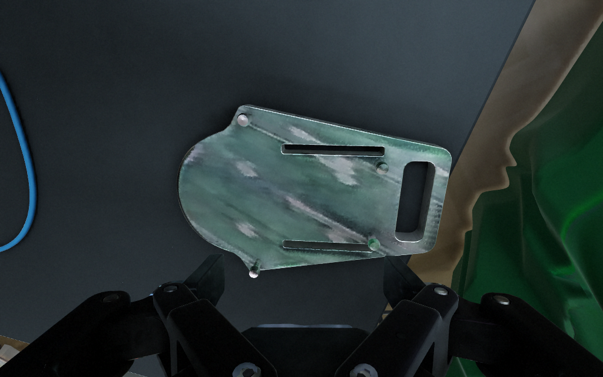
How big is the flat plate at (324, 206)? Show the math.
Physical size: about 28.2 cm
Edge pixels: (177, 174), (438, 231)
Size in the image = sqrt((438 - 177)^2 + (231 - 174)^2) = 267 px
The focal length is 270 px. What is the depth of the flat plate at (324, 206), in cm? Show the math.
Depth = focal length * physical size / size in the image = 270 * 28.2 / 267 = 28.5 cm
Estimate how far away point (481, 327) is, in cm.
9.2
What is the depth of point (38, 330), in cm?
41.6
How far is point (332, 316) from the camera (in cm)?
36.1
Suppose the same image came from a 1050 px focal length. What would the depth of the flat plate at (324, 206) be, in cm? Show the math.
Depth = focal length * physical size / size in the image = 1050 * 28.2 / 267 = 110.9 cm
